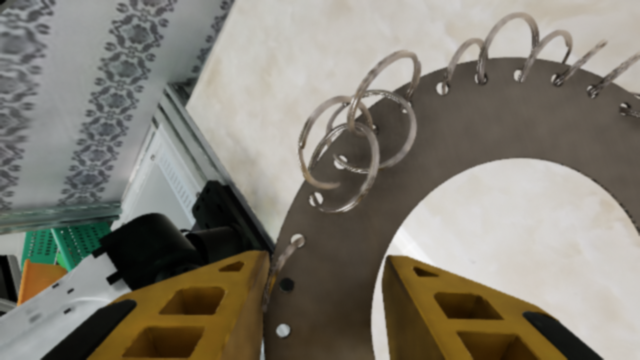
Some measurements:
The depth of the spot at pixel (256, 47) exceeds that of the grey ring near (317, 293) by 35.1 cm.
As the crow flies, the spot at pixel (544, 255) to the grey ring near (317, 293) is 24.4 cm.
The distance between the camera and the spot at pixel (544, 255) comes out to 25.4 cm.
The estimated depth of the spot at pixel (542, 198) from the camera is 25.4 cm.
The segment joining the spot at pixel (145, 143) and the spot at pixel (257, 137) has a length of 30.9 cm.
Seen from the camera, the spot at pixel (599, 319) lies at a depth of 23.6 cm.
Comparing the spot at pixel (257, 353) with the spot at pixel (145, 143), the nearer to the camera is the spot at pixel (257, 353).
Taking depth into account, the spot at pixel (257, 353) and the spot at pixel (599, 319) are 27.0 cm apart.
